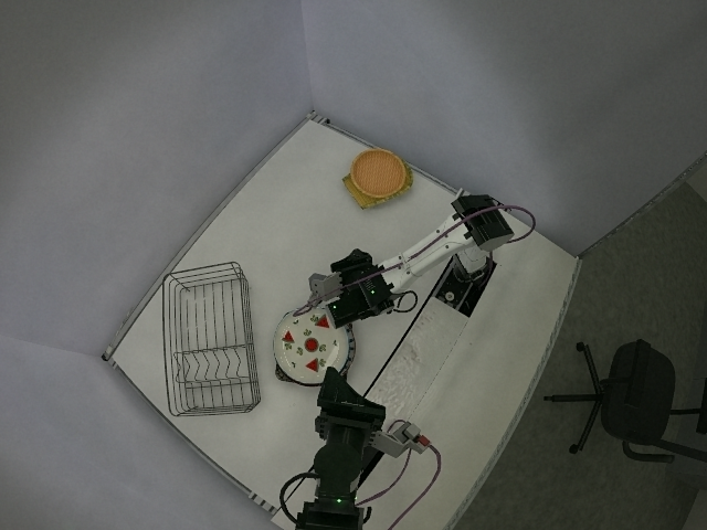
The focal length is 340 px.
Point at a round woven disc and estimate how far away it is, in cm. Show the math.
Location: (367, 167)
Opposite edges: (350, 172), (406, 172)
Apparent size = 406 - 350 = 56 px
Real size: about 18.0 cm
Depth = focal length * real size / apparent size = 340 * 18.0 / 56 = 109.3 cm
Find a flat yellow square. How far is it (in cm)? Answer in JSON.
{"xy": [366, 199], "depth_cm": 104.9}
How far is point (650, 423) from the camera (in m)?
1.01
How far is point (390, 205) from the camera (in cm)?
105.9
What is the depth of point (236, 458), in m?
0.79
